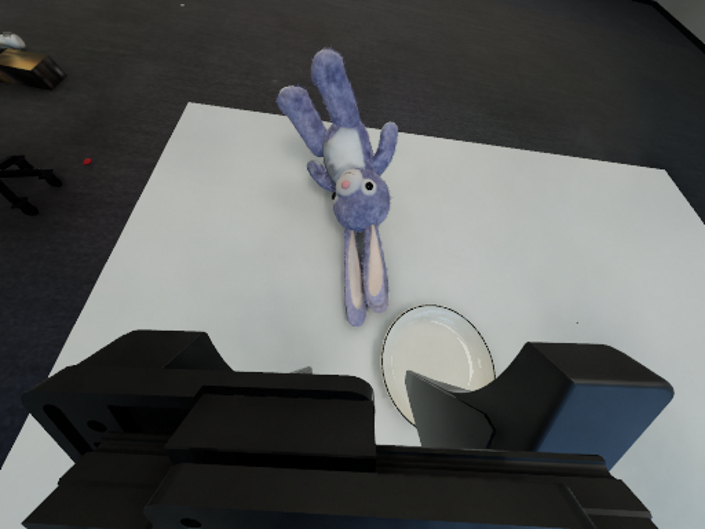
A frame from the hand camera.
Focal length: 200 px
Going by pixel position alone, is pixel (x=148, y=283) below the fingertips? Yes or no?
No
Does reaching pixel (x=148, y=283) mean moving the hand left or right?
Left
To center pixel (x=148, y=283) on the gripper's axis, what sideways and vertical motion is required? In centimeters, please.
34.6 cm to the left, 2.6 cm down
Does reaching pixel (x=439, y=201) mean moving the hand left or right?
Right
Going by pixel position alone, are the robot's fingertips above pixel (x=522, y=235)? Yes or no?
No
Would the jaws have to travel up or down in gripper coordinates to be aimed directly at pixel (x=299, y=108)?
Up
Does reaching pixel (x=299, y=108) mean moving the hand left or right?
Left
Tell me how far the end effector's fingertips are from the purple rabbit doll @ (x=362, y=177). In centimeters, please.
About 29.9 cm
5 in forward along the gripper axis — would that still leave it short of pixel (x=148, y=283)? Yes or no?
Yes
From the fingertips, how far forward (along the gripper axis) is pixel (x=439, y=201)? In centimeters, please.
About 40.0 cm
